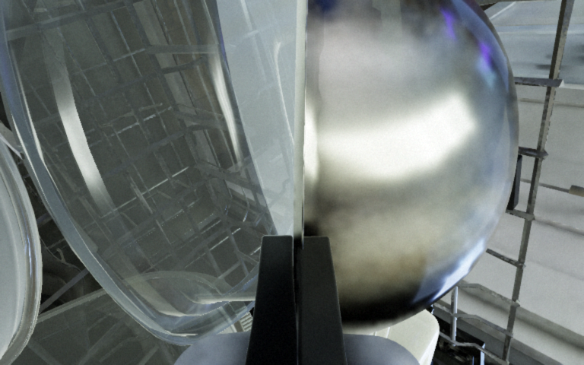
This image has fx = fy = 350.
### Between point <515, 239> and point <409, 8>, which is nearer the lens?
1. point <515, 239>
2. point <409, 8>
2

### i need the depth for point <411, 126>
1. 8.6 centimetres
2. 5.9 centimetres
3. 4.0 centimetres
1

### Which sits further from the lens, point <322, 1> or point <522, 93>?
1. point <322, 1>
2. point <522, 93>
2

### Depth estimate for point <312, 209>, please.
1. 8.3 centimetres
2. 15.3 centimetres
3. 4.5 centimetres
1

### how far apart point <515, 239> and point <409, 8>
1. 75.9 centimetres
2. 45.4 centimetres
2

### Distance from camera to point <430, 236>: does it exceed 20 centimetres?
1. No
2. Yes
1

